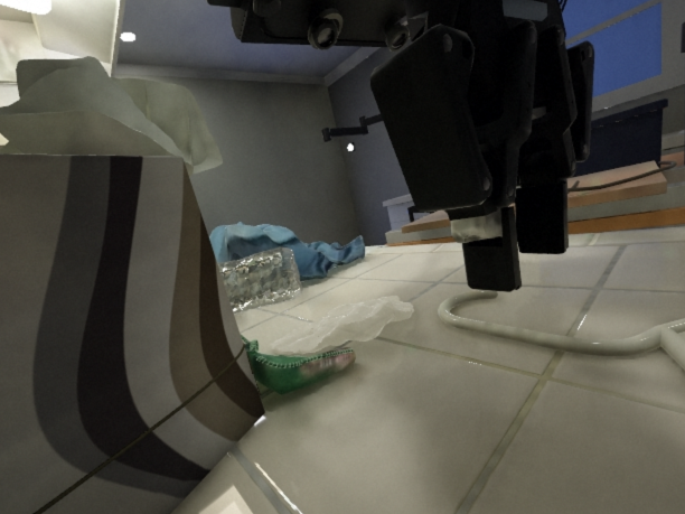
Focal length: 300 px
Question: I'd like the distance from the camera to the point at (58, 420).
Answer: Roughly 7.4 cm

Question: What's the depth of the point at (152, 302) in this frame?
Answer: Roughly 10.3 cm

Question: I'd like the distance from the camera to the point at (303, 283).
Answer: Roughly 40.2 cm

Question: Tell me the distance between the camera and the point at (245, 478).
Answer: Roughly 10.8 cm

Question: How far from the camera would you say the point at (171, 460) is?
Answer: Roughly 10.0 cm

Question: Give the depth of the point at (72, 55) relative to the camera.
Answer: Roughly 79.3 cm

Question: What's the depth of the point at (329, 451) in this frame?
Answer: Roughly 11.4 cm

